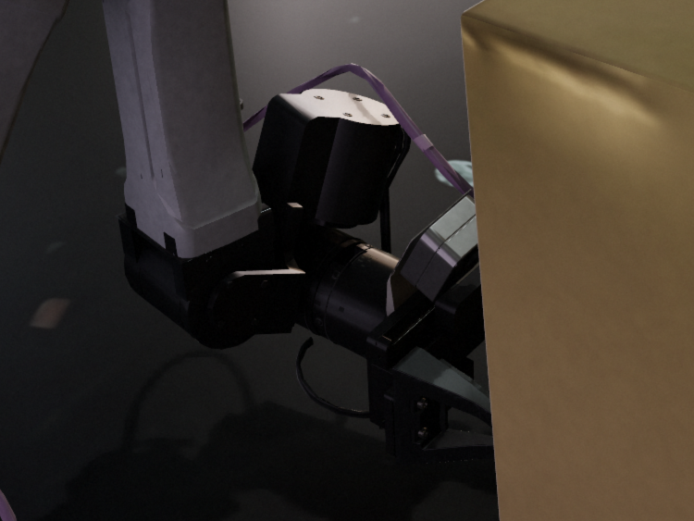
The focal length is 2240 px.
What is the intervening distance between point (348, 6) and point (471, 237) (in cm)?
61.8

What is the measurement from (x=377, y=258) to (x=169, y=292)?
0.116m

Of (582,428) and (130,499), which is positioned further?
(130,499)

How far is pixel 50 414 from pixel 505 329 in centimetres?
37.2

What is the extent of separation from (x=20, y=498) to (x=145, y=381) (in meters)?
0.119

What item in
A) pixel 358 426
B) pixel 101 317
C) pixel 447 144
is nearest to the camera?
pixel 358 426

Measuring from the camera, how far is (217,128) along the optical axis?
1133 millimetres

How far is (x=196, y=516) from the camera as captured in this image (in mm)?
1215

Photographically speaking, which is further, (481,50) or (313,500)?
(313,500)

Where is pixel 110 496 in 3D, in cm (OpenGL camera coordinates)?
(-13.0, -13.0, -123.7)

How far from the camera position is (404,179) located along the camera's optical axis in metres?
1.489

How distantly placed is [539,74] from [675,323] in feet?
0.395

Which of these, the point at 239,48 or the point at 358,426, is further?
the point at 239,48

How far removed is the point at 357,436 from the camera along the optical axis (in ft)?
4.137

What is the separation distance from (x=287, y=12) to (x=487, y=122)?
75.4cm

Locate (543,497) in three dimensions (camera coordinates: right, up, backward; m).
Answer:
(0.094, -0.113, -1.074)

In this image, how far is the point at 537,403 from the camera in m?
1.043

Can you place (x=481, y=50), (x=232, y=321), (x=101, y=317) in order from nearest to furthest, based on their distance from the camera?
(x=481, y=50), (x=232, y=321), (x=101, y=317)

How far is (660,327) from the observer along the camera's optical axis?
3.142 ft

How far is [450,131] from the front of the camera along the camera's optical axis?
153.5cm

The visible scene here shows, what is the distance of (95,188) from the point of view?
1.519 meters

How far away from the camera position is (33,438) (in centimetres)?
128.9

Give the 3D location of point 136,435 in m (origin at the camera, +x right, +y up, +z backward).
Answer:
(-0.120, -0.100, -1.282)
